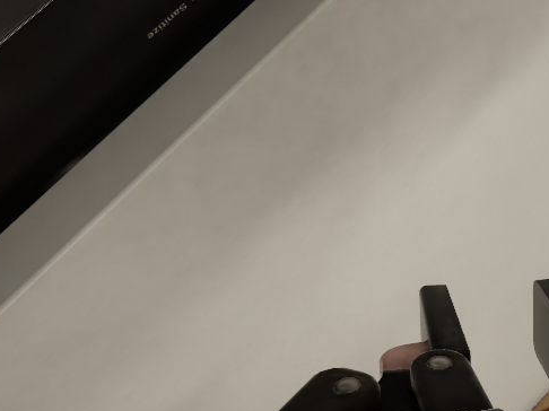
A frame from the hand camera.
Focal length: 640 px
What is the Euclidean distance from the gripper fingertips to the surface at column 121, row 278? Say it as you would aloud.
eleven centimetres
